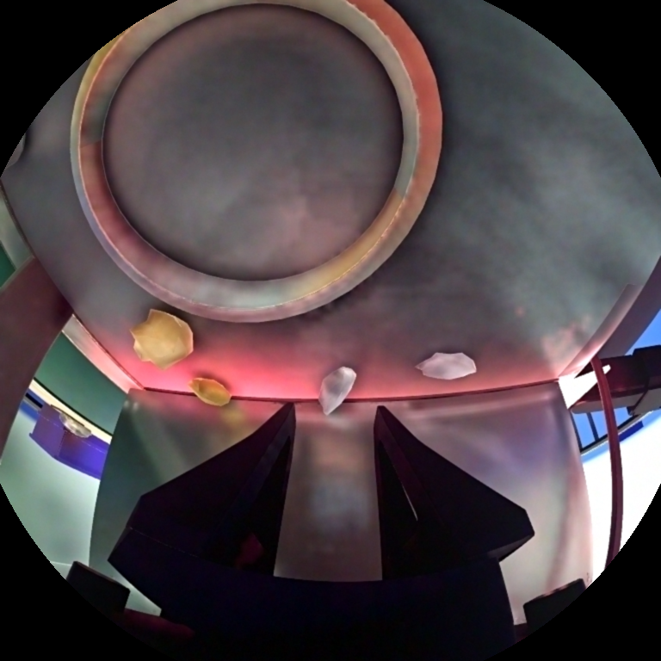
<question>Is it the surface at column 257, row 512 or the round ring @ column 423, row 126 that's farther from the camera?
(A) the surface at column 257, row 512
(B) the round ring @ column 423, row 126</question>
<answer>A</answer>
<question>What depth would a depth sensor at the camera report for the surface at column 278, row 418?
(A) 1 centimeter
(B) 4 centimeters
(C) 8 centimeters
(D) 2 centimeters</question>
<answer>C</answer>
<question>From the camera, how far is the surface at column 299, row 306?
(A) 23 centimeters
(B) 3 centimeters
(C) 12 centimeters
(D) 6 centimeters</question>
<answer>D</answer>
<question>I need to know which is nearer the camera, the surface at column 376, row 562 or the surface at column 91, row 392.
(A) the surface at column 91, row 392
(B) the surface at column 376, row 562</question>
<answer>B</answer>
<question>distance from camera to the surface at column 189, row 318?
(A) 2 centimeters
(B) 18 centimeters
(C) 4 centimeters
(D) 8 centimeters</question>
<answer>D</answer>
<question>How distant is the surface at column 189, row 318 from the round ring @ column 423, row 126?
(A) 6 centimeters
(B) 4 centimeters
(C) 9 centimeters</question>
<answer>C</answer>
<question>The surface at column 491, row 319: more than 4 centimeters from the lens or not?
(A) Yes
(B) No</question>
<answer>A</answer>
